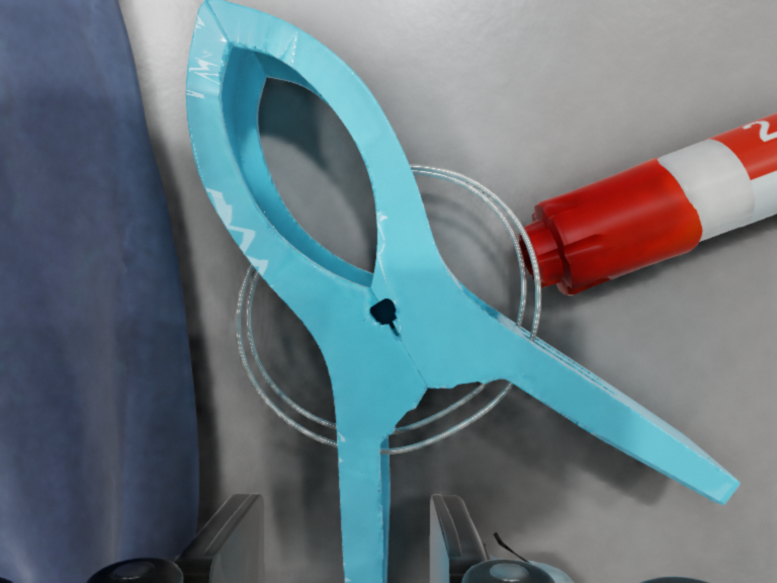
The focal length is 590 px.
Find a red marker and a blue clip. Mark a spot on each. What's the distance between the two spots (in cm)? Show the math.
Red marker: pixel (732, 192), depth ≈ 10.2 cm
Blue clip: pixel (416, 329), depth ≈ 10.1 cm
Gap across the image ≈ 6.0 cm
Depth gap = 10.2 − 10.1 = 0.1 cm
Straight-line distance = √(gap across the image² + depth gap²) = √(6.0² + 0.1²) = 6.0 cm
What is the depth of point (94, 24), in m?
0.113
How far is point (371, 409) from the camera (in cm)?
10.3
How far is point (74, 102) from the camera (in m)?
0.115
